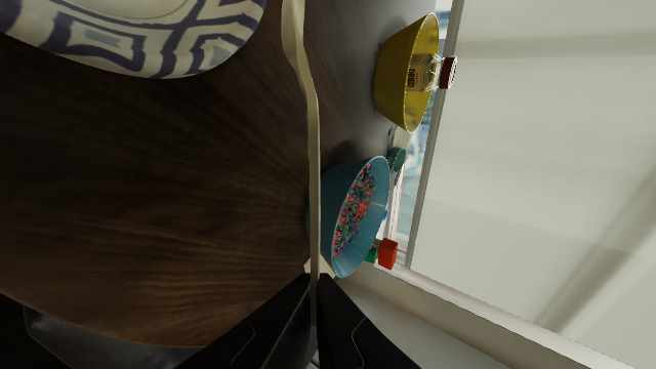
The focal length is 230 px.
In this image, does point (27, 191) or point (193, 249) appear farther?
point (193, 249)

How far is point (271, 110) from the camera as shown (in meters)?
0.21

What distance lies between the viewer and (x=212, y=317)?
0.728 feet

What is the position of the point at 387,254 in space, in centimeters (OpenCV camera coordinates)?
(11.9, 14.0, 45.3)

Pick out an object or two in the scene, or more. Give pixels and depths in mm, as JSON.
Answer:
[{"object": "yellow bowl", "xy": [384, 101], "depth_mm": 359}, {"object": "red block", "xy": [386, 256], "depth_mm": 458}, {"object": "spoon", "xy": [288, 43], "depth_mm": 93}]

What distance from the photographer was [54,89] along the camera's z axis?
0.11 m

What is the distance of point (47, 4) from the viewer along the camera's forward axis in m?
0.08

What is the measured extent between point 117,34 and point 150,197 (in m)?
0.09

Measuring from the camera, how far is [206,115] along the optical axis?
167mm

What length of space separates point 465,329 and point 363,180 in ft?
5.14

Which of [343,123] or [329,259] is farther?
[343,123]

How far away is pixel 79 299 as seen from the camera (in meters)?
0.13

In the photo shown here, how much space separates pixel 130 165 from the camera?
0.450ft

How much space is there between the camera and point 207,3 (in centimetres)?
13.0

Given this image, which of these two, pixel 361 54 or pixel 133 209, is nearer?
pixel 133 209

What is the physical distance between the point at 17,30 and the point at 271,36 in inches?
6.00

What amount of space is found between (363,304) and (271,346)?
1.84m

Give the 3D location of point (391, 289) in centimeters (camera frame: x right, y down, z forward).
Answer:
(43.9, 73.2, 158.5)
